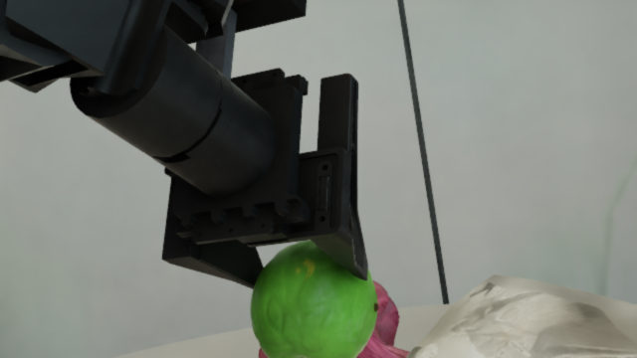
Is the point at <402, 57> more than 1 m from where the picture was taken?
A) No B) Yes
B) Yes
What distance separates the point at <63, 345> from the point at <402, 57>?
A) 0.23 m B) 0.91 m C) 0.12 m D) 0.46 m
B) 0.91 m
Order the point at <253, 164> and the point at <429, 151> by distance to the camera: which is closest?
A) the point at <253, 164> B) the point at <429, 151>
A) the point at <253, 164>
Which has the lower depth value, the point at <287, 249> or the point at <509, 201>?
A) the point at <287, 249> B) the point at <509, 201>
A) the point at <287, 249>
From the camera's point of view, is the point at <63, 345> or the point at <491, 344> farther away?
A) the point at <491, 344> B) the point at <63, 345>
B) the point at <63, 345>
